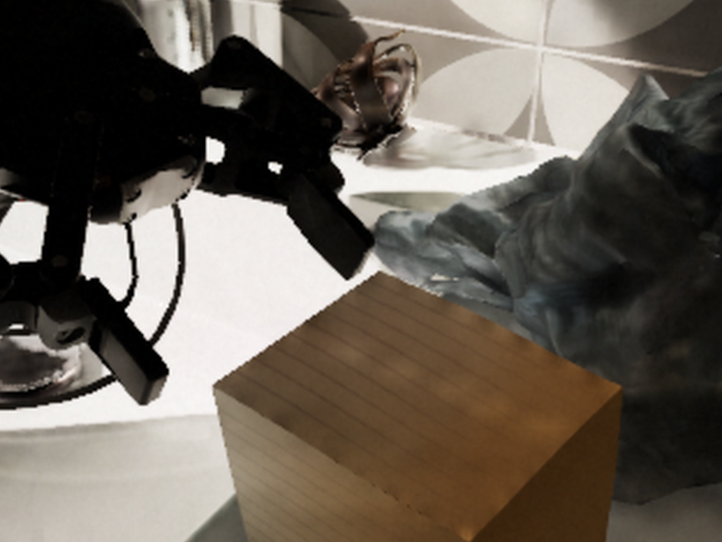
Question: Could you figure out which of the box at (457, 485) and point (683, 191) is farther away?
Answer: Point (683, 191)

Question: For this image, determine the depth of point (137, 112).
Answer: 12.5 in

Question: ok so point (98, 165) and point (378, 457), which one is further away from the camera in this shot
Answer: Point (98, 165)

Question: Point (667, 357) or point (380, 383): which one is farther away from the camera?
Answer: Point (667, 357)

